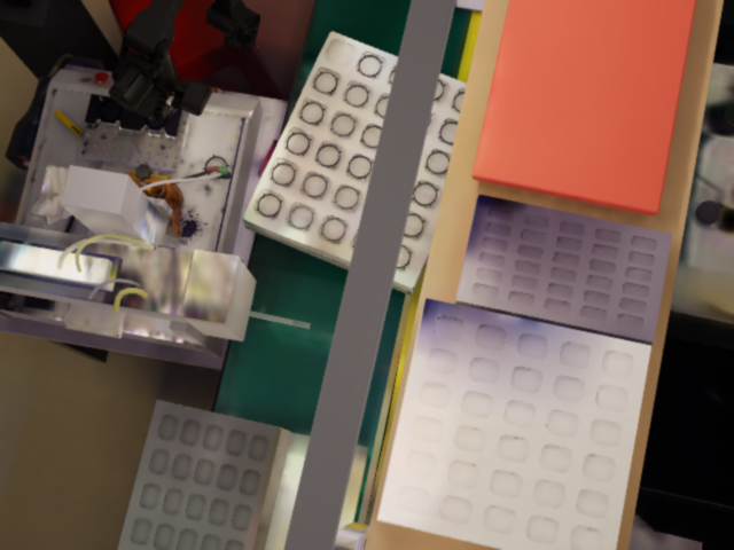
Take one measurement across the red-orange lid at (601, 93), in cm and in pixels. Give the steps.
True size ≈ 29.1 cm
Edges: (494, 72), (677, 108)
Size in pixels = √((677 − 494)² + (108 − 72)²) = 187 px
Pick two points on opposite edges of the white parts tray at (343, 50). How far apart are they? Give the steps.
True size ≈ 43.7 cm
Edges: (294, 245), (372, 46)
Size in pixels = √((372 − 294)² + (245 − 46)²) = 214 px
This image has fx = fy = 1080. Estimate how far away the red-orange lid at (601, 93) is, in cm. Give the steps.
Distance from the camera = focal length × true size ÷ size in pixels = 1080 × 29.1 ÷ 187 = 168.1 cm
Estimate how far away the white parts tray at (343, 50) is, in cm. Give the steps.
Distance from the camera = focal length × true size ÷ size in pixels = 1080 × 43.7 ÷ 214 = 220.5 cm
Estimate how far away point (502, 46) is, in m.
1.717
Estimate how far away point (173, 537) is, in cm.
194.4
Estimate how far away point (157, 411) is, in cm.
199.2
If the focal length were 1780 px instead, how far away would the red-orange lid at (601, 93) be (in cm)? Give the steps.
Distance from the camera = focal length × true size ÷ size in pixels = 1780 × 29.1 ÷ 187 = 277.0 cm
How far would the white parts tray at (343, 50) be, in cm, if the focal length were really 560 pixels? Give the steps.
Distance from the camera = focal length × true size ÷ size in pixels = 560 × 43.7 ÷ 214 = 114.4 cm
